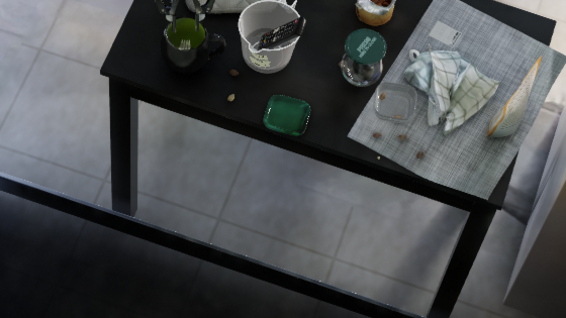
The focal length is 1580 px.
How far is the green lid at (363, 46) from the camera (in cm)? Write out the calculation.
Actual size ≈ 8.9 cm
Endpoints: (344, 46), (386, 46)
Apparent size = 386 − 344 = 42 px
Depth = focal length × actual size / apparent size = 1580 × 8.9 / 42 = 334.8 cm
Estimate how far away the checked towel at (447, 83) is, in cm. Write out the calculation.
Actual size ≈ 18.6 cm
Endpoints: (421, 52), (473, 114)
Apparent size = √((473 − 421)² + (114 − 52)²) = 81 px
Depth = focal length × actual size / apparent size = 1580 × 18.6 / 81 = 362.8 cm
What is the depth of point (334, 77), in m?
3.427
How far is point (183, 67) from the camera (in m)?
3.336
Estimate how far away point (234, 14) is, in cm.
348.8
